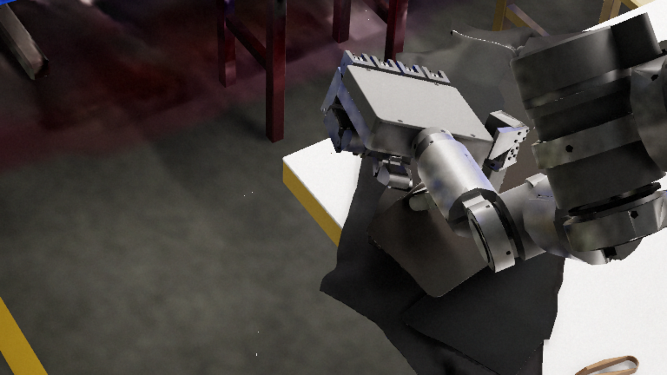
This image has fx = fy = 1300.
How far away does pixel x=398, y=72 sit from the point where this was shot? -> Depth: 1.32 m.
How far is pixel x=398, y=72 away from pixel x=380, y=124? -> It comes to 0.13 m.
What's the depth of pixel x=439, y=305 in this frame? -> 1.36 m.
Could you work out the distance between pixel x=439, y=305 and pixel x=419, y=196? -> Approximately 0.12 m.
